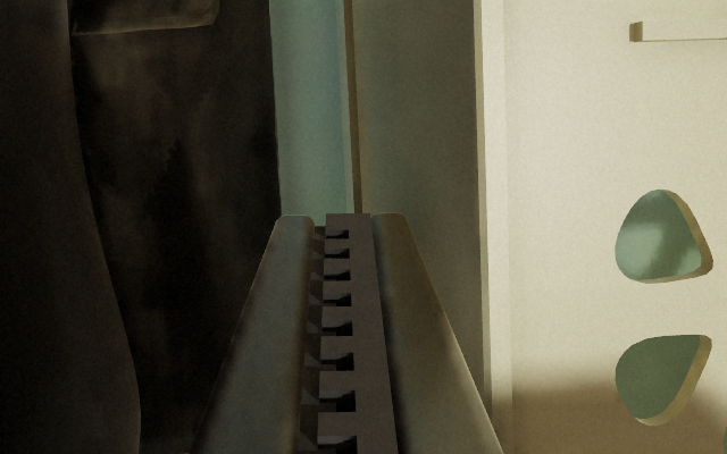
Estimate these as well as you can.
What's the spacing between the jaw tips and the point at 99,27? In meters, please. 0.324
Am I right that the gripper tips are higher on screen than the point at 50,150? no
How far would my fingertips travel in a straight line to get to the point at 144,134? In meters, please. 0.366
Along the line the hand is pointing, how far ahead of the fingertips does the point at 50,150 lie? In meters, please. 0.259
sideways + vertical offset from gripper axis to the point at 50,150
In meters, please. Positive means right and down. (-0.128, 0.054)
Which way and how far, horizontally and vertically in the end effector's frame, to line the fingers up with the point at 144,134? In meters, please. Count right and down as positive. (-0.108, 0.069)
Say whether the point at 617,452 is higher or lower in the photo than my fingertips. lower
